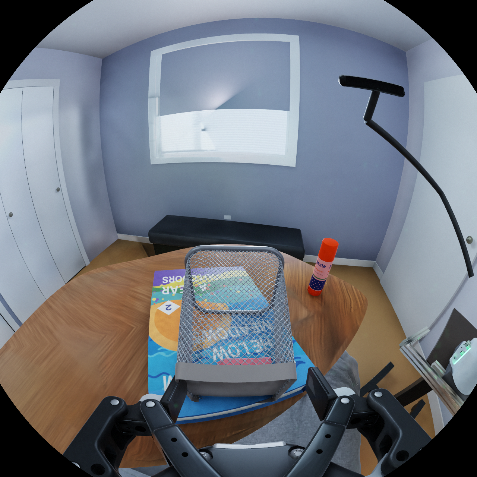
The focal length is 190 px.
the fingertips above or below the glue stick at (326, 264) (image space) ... Below.
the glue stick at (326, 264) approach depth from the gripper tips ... 0.156 m.
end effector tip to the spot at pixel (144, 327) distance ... 0.192 m.
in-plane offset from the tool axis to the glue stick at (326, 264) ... Right 0.134 m and up 0.071 m.
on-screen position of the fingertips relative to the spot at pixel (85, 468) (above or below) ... Above.
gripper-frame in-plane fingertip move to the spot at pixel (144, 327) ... Left 0.145 m and down 0.023 m.
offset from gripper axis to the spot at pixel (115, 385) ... Left 0.155 m and down 0.077 m.
